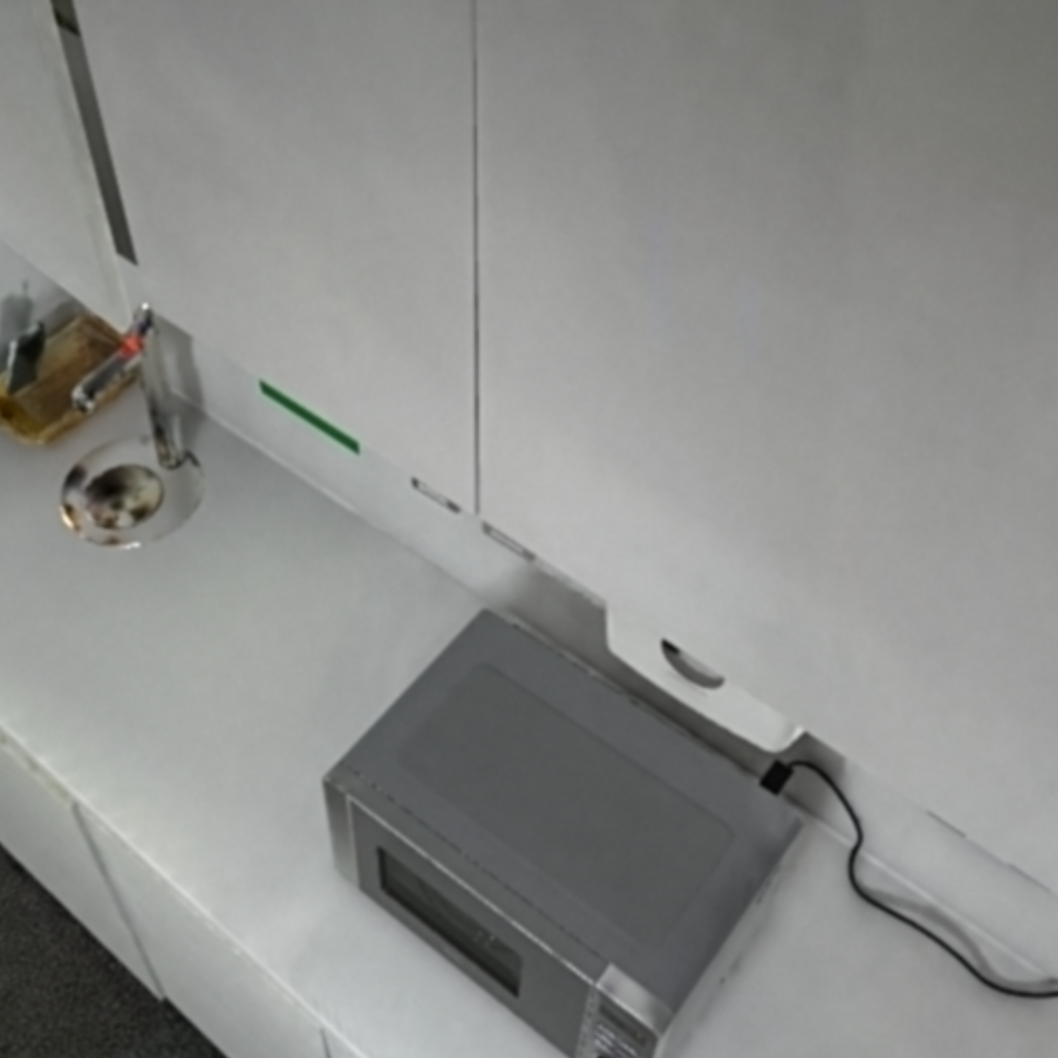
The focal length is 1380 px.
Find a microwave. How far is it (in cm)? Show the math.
Location: (492, 806)
Endpoints: (382, 714), (737, 955)
Size in the image = √((737 - 382)² + (955 - 714)²) = 429 px
Real size ≈ 45.1 cm
Distance from the camera = focal length · real size / size in the image = 1380 · 45.1 / 429 = 145.1 cm
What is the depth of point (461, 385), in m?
1.144
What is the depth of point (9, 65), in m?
1.262
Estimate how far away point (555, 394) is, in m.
1.059
